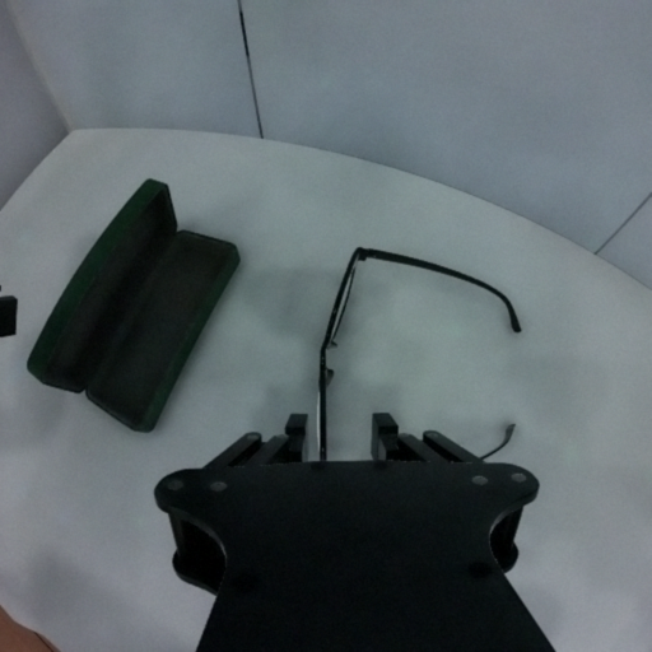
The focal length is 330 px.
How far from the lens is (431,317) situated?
9.44 inches

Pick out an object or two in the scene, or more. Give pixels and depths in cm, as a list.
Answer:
- green glasses case (119, 338): 22.1 cm
- black glasses (329, 373): 18.5 cm

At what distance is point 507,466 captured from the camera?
0.069 meters

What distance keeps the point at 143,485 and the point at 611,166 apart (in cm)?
45.7

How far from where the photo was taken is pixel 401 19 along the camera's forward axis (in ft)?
0.541

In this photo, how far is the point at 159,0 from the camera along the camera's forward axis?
6.98 inches

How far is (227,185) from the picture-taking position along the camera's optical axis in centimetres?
29.8

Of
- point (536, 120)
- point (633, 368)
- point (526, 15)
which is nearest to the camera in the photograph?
point (526, 15)

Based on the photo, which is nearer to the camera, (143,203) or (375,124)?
(143,203)

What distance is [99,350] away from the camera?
0.208 meters

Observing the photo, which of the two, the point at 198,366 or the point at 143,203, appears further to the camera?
the point at 198,366

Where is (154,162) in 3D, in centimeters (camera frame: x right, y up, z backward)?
(-20.7, 19.8, -32.2)

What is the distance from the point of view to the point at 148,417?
0.630 feet

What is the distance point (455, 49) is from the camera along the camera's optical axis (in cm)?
17.2

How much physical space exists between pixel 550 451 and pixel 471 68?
0.303 meters

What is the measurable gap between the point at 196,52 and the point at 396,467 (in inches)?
15.46

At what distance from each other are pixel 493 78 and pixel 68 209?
1.545 feet

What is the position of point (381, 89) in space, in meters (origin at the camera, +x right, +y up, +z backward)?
(0.049, 0.208, -0.232)
